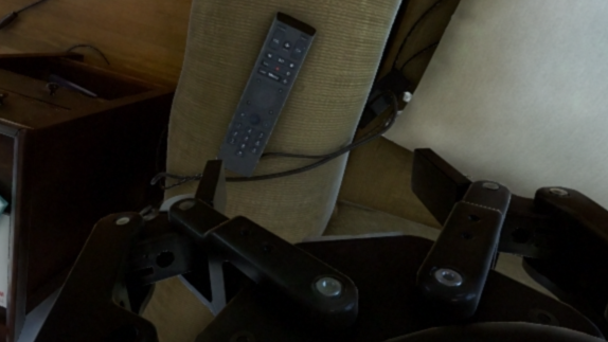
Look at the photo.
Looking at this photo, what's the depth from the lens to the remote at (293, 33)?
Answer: 34.8 centimeters
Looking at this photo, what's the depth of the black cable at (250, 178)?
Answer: 42.6 centimeters
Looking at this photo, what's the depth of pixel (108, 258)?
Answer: 8.9 centimeters
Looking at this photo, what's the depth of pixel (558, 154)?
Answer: 49.5 centimeters
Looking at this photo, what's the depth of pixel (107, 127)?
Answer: 72.6 centimeters
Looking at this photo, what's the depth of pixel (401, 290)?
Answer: 8.6 centimeters
